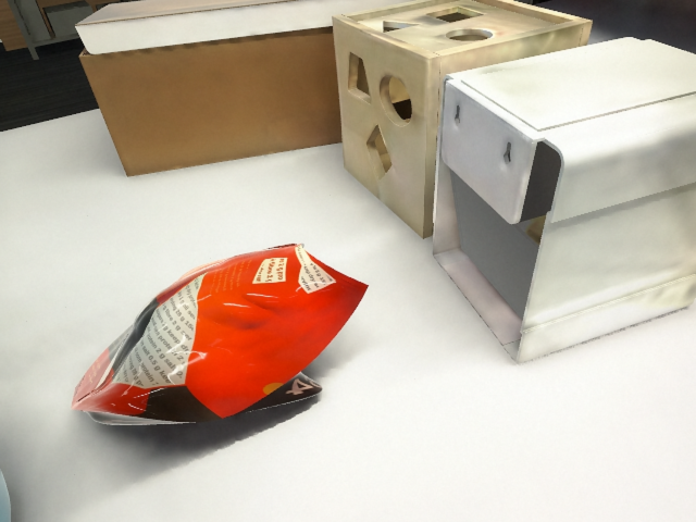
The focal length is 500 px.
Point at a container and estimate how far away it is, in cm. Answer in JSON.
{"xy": [562, 161], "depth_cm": 21.2}
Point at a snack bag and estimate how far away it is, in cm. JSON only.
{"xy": [219, 331], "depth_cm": 23.8}
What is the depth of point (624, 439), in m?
0.253
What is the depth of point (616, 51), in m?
0.290
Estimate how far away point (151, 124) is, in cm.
48.7
